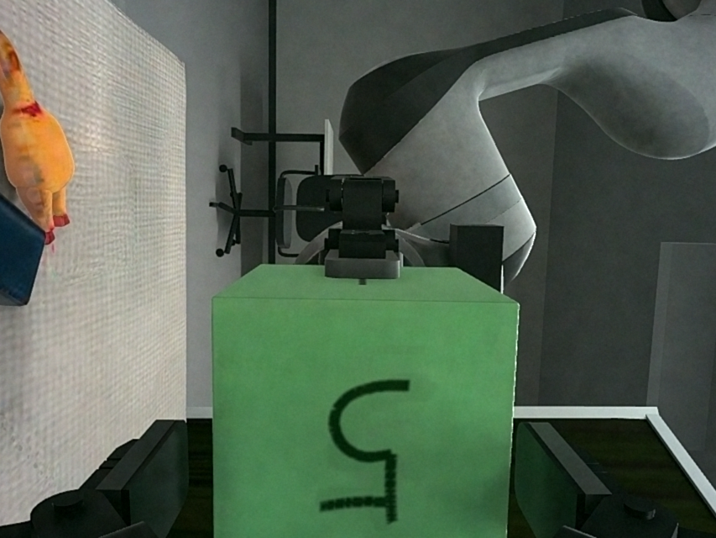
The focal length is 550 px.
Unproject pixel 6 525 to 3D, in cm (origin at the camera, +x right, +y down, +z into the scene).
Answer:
(-6.4, 4.7, 9.9)

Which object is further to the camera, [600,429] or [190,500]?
[600,429]

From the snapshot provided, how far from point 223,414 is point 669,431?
5.035 feet

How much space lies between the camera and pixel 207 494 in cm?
116.0

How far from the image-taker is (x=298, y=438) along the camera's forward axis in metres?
0.126

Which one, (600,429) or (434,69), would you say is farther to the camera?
(600,429)

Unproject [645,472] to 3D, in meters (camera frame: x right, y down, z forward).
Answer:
(0.650, 0.461, 1.262)

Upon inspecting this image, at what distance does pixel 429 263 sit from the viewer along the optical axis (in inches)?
13.01

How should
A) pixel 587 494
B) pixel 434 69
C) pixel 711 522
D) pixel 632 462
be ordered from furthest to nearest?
1. pixel 632 462
2. pixel 711 522
3. pixel 434 69
4. pixel 587 494

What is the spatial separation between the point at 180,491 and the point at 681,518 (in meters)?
1.319

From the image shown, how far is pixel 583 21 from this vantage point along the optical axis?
16.45 inches

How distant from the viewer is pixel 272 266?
0.600 ft

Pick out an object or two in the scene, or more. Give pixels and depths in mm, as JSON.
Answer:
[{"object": "orange rubber chicken", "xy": [36, 177], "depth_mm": 392}]

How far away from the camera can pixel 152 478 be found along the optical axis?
117mm

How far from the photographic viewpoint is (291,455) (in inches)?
4.99

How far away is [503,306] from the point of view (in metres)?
0.124

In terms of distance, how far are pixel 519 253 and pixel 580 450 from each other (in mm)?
267

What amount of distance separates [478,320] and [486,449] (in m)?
0.030
